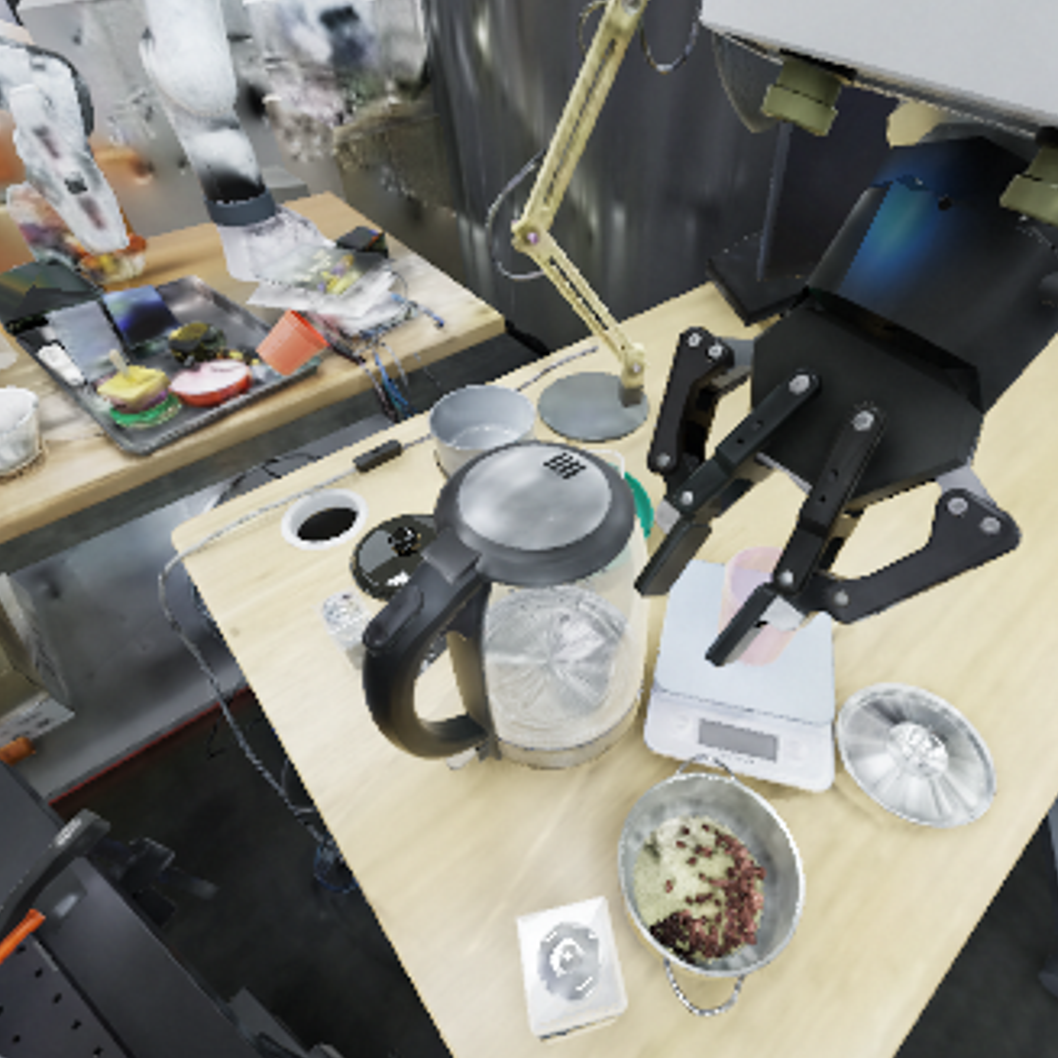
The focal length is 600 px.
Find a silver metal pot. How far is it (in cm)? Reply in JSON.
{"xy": [674, 797], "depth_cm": 45.6}
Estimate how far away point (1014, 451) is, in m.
0.747
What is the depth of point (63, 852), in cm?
44.1
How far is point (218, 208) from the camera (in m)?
1.130
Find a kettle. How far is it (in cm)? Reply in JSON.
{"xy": [509, 593], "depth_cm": 34.0}
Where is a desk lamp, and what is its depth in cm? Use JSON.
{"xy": [596, 418], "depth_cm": 77.6}
